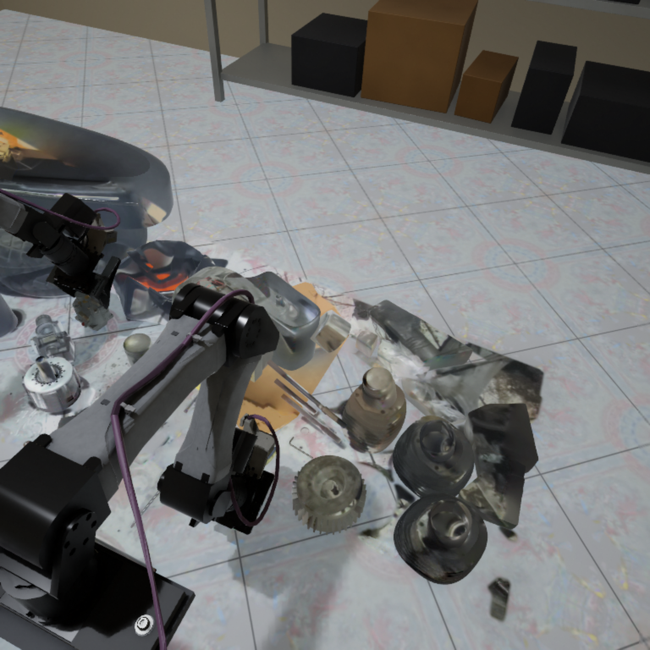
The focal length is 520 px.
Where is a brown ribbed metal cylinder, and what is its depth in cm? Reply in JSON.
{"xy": [368, 423], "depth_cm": 100.2}
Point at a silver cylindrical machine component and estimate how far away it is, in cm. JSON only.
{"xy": [55, 381], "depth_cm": 102.8}
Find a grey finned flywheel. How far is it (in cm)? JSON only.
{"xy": [320, 498], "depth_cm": 88.8}
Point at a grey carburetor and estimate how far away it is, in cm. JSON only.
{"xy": [41, 344], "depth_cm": 111.2}
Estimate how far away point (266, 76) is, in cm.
203.2
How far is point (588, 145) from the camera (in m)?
1.71
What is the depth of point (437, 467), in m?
0.93
